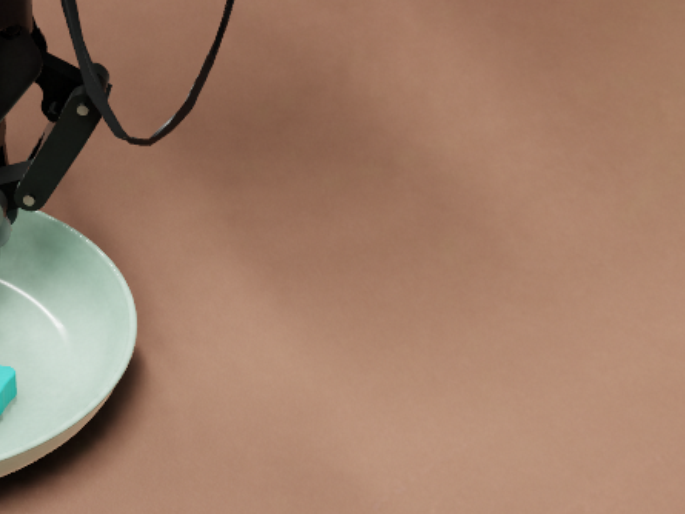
**Question:** what depth is the spot at (421,479) at
Answer in a sentence.
**Answer:** It's roughly 1.42 meters from the lens.

**Question:** The spot at (517,54) — depth? Tell me briefly.
**Answer:** 1.68 meters, roughly.

**Question:** Estimate the real-world distance between the spot at (421,479) and the spot at (213,419). Tell me briefly.
**Answer:** Roughly 0.09 meters.

